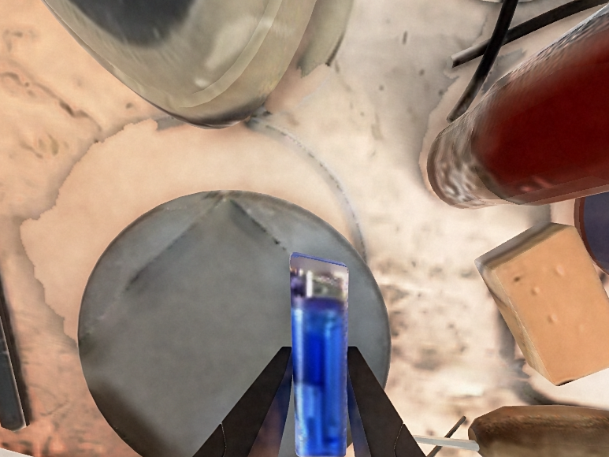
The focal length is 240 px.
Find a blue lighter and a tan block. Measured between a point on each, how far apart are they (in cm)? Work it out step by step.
Blue lighter: at (329, 290), depth ~ 8.7 cm
Tan block: at (566, 329), depth ~ 9.7 cm
Difference across the image ~ 9.7 cm
Depth difference = 9.7 - 8.7 = 1.0 cm
Distance = sqrt(difference across the image**2 + depth difference**2) = sqrt(9.7**2 + 1.0**2) = 9.8 cm
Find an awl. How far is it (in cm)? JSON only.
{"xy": [601, 450], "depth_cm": 9.2}
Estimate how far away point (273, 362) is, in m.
0.084
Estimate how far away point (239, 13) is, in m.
0.061
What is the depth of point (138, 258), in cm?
9.9
